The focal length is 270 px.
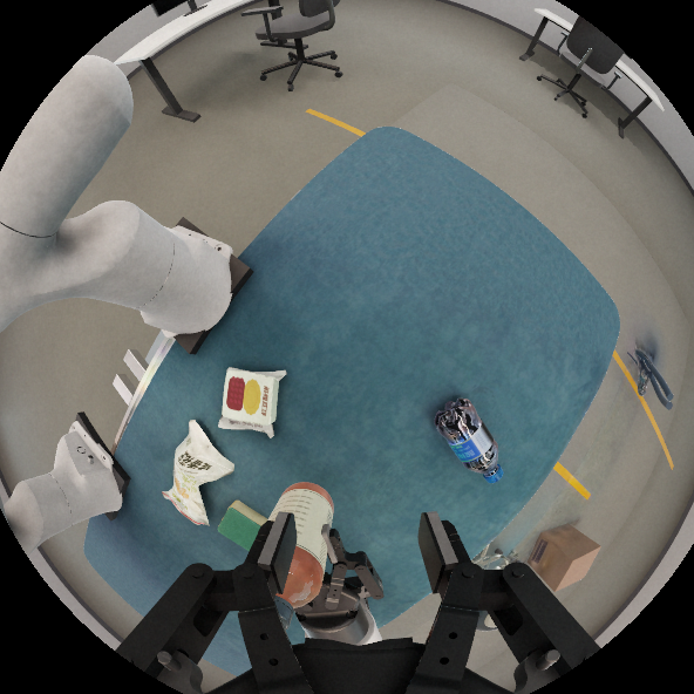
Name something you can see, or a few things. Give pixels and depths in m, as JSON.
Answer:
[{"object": "white snack packet", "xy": [249, 400], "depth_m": 0.369}, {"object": "drink bottle", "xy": [465, 421], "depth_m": 0.326}]

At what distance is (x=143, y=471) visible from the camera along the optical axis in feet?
1.31

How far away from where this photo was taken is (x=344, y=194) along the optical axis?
41.9cm

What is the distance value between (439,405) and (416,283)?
0.19 m

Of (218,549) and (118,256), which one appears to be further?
(218,549)

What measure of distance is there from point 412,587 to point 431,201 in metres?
0.72

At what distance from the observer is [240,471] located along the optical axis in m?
0.39

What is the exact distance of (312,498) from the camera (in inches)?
10.01

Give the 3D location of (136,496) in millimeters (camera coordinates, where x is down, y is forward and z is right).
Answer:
(320, 395, -450)

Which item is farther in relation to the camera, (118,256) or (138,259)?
(138,259)

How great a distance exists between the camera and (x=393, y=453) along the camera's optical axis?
1.268ft

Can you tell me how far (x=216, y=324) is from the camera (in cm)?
41.1

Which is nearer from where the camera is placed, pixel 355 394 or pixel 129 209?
pixel 129 209

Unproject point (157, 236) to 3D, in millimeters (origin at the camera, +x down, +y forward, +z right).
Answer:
(-118, 228, -207)

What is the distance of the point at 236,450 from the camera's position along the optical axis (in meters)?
0.40

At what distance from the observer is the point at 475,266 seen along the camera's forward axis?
1.318 feet

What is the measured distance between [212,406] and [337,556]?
0.999 feet

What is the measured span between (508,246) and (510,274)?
55 mm
